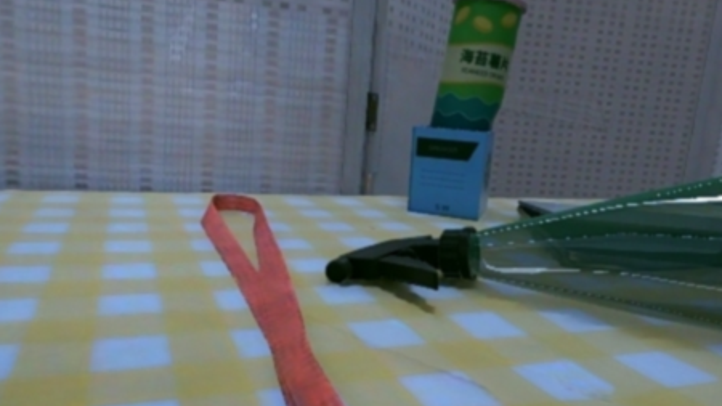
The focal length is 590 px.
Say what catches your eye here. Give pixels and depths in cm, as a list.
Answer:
- green can (478, 71): 55.8 cm
- blue box (456, 156): 56.5 cm

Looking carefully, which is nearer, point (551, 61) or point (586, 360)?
point (586, 360)

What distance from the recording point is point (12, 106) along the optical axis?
2.026ft

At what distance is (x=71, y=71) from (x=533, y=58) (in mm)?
861

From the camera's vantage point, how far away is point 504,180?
1.214m

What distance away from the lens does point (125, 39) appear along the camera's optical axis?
0.645 metres

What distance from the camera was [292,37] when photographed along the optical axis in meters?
0.708

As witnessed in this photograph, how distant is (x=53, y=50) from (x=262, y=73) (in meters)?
0.223

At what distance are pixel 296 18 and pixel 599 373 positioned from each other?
0.575 metres

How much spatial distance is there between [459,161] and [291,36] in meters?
0.277

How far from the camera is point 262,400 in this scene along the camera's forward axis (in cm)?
19.4

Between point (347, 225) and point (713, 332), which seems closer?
point (713, 332)

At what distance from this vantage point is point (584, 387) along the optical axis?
0.224 m

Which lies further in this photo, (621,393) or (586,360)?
(586,360)

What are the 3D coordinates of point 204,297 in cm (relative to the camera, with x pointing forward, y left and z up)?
(29.0, 7.8, -4.7)

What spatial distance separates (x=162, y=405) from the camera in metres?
0.186

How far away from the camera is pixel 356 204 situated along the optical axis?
602 millimetres

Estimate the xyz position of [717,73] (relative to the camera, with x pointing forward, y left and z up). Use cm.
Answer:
(123.5, -72.8, 26.4)
